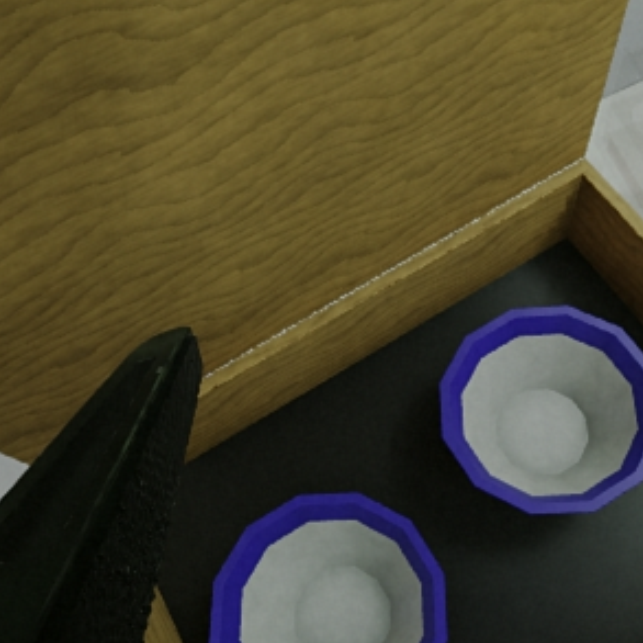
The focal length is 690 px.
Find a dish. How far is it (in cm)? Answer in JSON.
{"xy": [562, 444], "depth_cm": 28.2}
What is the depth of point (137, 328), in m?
0.218
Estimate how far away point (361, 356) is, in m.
0.311
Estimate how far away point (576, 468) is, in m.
0.274
